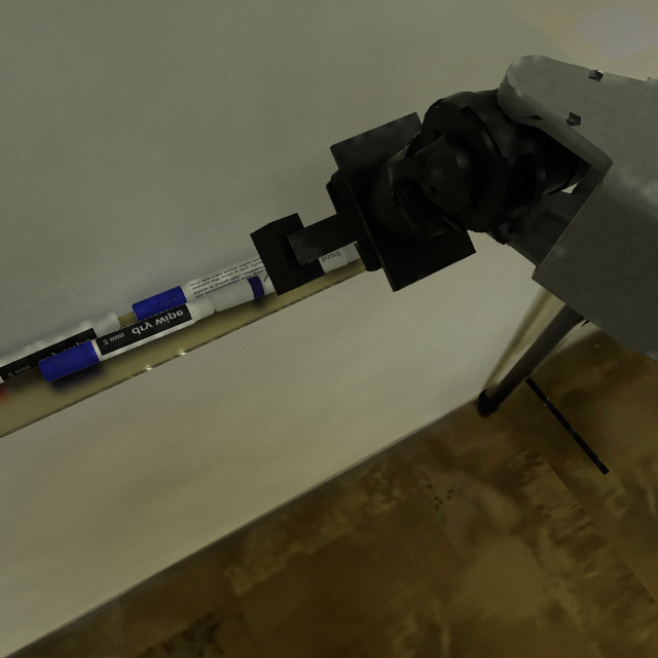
Operator: How far back from the lens is pixel [464, 151], in mm?
Robot: about 312 mm
Operator: Where along the depth axis is the blue-capped marker seen at [150, 327], counting from the camera, in mm?
Robot: about 535 mm
Operator: Say the depth of pixel [200, 16]. Use mm.
Robot: about 389 mm
Operator: Pixel [15, 269] — depth, in mm?
Robot: about 461 mm
Operator: Checking: how far is pixel [411, 206] from my camera right now, in mm?
Robot: about 375 mm
